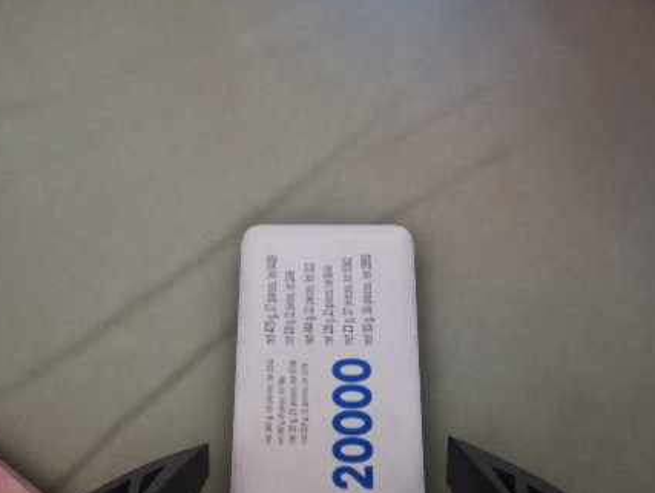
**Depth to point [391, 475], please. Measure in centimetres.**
~15.3 centimetres.

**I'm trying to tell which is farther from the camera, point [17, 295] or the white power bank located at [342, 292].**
Point [17, 295].

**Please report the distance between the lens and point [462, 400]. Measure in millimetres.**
~184 millimetres.

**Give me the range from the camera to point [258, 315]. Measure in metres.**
~0.162 metres.

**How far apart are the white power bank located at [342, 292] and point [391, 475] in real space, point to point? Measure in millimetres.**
~63 millimetres.

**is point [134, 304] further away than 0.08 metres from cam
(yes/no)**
Yes.

